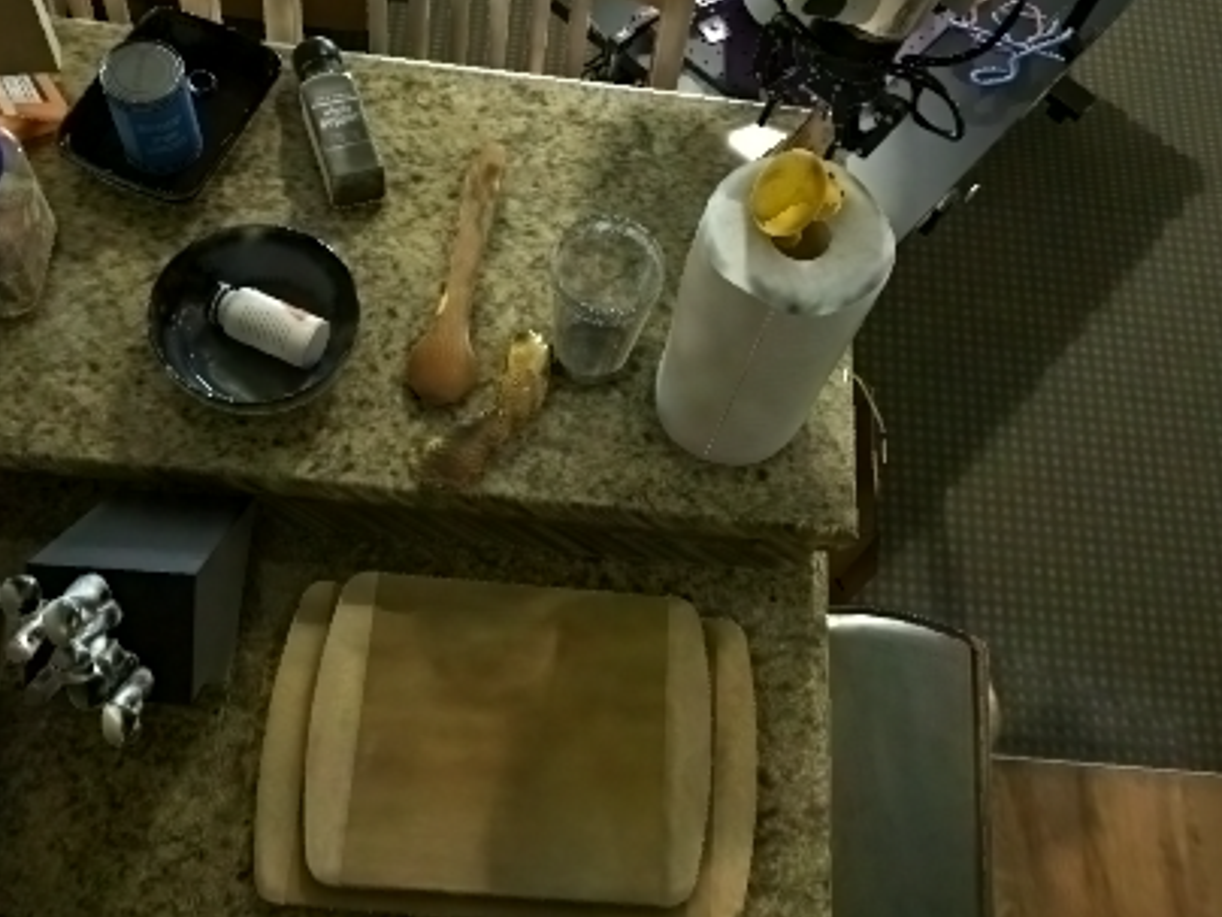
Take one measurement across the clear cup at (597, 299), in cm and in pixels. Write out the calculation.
Physical size ≈ 9.5 cm
Edges: (551, 299), (661, 299)
Size in pixels = 661 - 551 = 110 px
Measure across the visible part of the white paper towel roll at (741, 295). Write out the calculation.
Physical size ≈ 15.0 cm
Edges: (686, 264), (843, 354)
Size in pixels = √((843 - 686)² + (354 - 264)²) = 181 px
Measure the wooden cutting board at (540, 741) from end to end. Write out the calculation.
Physical size ≈ 36.3 cm
Edges: (309, 726), (710, 753)
Size in pixels = √((710 - 309)² + (753 - 726)²) = 402 px
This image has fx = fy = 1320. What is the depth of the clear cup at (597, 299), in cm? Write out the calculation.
Depth = focal length × physical size / size in pixels = 1320 × 9.5 / 110 = 114.0 cm
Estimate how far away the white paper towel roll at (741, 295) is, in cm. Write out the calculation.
Depth = focal length × physical size / size in pixels = 1320 × 15.0 / 181 = 109.4 cm
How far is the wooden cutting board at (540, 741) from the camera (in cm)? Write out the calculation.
Depth = focal length × physical size / size in pixels = 1320 × 36.3 / 402 = 119.2 cm
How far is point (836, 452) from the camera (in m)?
1.260
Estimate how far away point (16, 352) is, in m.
1.207
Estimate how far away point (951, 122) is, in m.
1.742
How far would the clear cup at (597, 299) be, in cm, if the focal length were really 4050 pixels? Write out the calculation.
Depth = focal length × physical size / size in pixels = 4050 × 9.5 / 110 = 349.8 cm
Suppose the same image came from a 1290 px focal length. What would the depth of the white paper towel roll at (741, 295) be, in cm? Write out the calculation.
Depth = focal length × physical size / size in pixels = 1290 × 15.0 / 181 = 106.9 cm
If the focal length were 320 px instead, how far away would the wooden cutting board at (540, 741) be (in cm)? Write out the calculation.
Depth = focal length × physical size / size in pixels = 320 × 36.3 / 402 = 28.9 cm
